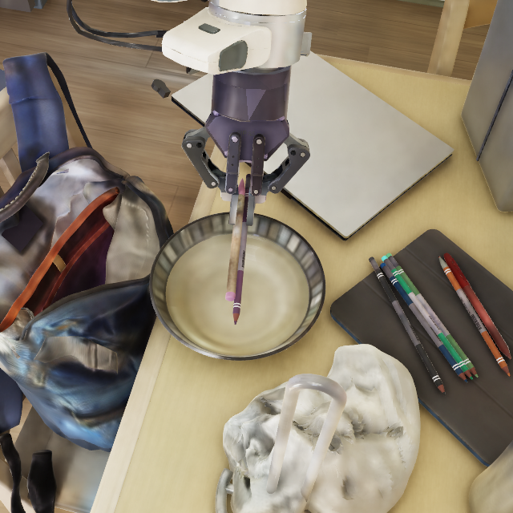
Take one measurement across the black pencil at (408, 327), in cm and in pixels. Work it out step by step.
Real size ≈ 18.9 cm
Opposite edges: (370, 257), (445, 395)
Apparent size = sqrt((445 - 370)^2 + (395 - 257)^2) = 157 px
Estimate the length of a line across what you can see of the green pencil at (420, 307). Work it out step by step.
Real size ≈ 18.1 cm
Opposite edges: (383, 256), (472, 379)
Apparent size = sqrt((472 - 383)^2 + (379 - 256)^2) = 152 px
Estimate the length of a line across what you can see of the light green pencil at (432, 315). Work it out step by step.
Real size ≈ 18.2 cm
Opposite edges: (387, 253), (477, 376)
Apparent size = sqrt((477 - 387)^2 + (376 - 253)^2) = 152 px
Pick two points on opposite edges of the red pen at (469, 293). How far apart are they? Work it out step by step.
Real size ≈ 15.1 cm
Opposite edges: (445, 253), (510, 359)
Apparent size = sqrt((510 - 445)^2 + (359 - 253)^2) = 124 px
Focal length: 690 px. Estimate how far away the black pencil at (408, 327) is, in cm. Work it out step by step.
Distance from the camera = focal length * real size / apparent size = 690 * 18.9 / 157 = 83.1 cm
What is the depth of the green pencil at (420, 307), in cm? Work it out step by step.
Distance from the camera = focal length * real size / apparent size = 690 * 18.1 / 152 = 82.2 cm
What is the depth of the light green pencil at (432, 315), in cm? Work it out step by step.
Distance from the camera = focal length * real size / apparent size = 690 * 18.2 / 152 = 82.6 cm
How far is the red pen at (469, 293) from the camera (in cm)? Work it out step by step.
Distance from the camera = focal length * real size / apparent size = 690 * 15.1 / 124 = 84.0 cm
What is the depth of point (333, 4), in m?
2.446
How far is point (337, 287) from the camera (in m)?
0.845
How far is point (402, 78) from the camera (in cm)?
107.2
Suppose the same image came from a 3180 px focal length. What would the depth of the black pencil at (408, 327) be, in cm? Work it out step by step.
Distance from the camera = focal length * real size / apparent size = 3180 * 18.9 / 157 = 382.8 cm
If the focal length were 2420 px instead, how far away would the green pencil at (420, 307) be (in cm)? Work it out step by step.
Distance from the camera = focal length * real size / apparent size = 2420 * 18.1 / 152 = 288.2 cm
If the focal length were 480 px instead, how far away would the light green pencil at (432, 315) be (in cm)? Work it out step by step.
Distance from the camera = focal length * real size / apparent size = 480 * 18.2 / 152 = 57.5 cm
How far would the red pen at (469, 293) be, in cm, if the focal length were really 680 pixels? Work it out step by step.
Distance from the camera = focal length * real size / apparent size = 680 * 15.1 / 124 = 82.8 cm
